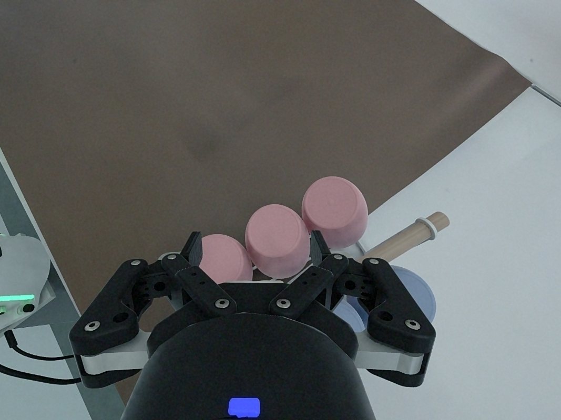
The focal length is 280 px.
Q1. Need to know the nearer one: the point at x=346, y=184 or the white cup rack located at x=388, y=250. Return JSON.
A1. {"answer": "white cup rack located at x=388, y=250"}

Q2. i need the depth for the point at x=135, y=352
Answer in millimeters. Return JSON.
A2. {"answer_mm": 104}

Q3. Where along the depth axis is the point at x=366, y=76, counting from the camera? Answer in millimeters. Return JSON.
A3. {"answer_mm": 507}

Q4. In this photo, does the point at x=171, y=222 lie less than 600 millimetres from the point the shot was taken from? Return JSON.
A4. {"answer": true}

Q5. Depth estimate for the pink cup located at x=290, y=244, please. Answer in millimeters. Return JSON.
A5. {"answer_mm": 260}

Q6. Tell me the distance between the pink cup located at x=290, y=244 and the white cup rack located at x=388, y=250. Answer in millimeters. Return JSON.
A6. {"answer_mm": 83}

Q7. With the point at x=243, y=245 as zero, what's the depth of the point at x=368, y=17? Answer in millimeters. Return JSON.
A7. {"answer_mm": 130}

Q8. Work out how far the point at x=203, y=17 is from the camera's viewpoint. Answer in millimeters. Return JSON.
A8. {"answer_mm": 559}

